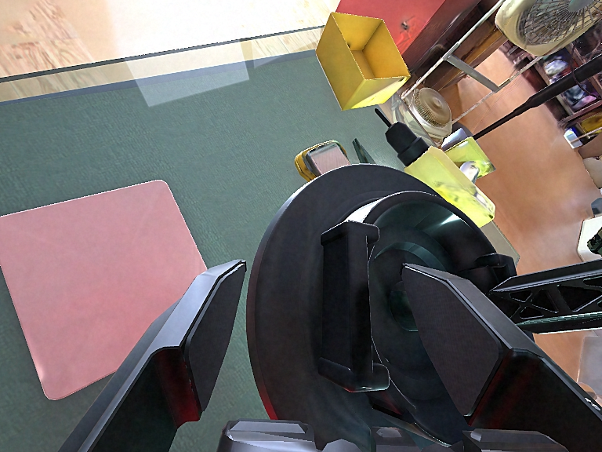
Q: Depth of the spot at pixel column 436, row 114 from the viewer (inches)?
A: 59.6 inches
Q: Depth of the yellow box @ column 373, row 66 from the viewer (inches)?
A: 16.6 inches
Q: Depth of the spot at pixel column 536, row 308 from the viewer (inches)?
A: 4.6 inches
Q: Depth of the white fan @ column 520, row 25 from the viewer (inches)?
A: 42.0 inches
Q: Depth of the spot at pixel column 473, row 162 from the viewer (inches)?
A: 17.6 inches
